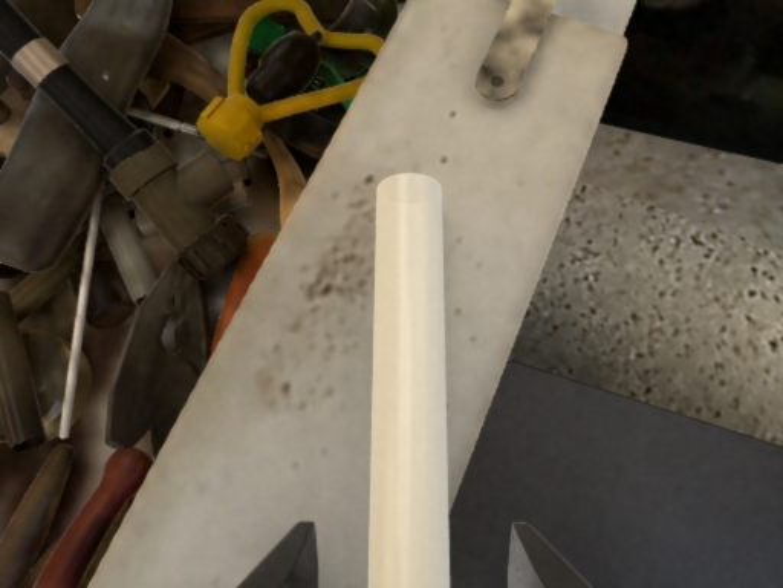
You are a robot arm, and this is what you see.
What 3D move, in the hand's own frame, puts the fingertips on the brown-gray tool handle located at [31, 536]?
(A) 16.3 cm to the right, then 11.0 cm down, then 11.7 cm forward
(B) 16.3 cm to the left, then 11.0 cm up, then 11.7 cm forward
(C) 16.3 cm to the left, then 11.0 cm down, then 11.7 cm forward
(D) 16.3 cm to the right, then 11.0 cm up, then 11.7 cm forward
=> C
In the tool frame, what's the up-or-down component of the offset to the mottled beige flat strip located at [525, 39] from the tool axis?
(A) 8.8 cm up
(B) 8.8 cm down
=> A
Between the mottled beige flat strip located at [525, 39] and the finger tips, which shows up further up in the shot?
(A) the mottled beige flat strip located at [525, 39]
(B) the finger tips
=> A
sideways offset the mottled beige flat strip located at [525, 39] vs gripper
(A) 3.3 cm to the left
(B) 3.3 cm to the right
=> B
